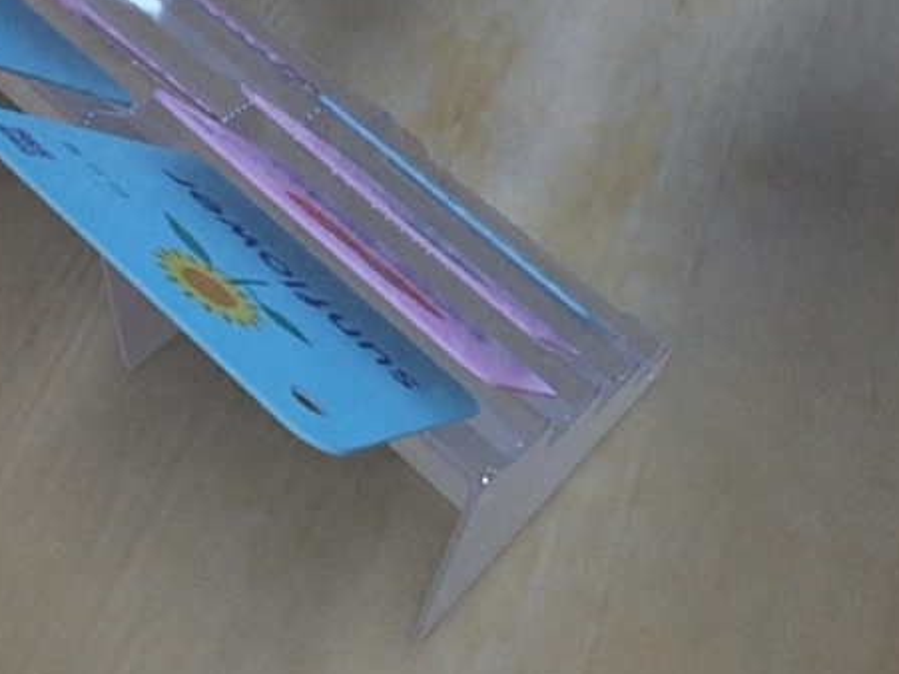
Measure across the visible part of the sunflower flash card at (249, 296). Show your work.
Actual size ≈ 8.1 cm
Edge pixels: (49, 119), (408, 436)
Size in the image = √((408 - 49)² + (436 - 119)²) = 479 px
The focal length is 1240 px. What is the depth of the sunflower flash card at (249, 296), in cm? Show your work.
Depth = focal length · actual size / size in the image = 1240 · 8.1 / 479 = 21.0 cm
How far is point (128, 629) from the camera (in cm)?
28.2
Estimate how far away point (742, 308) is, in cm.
35.2
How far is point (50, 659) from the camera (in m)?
0.276
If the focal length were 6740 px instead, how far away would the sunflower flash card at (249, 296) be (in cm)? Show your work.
Depth = focal length · actual size / size in the image = 6740 · 8.1 / 479 = 114.0 cm
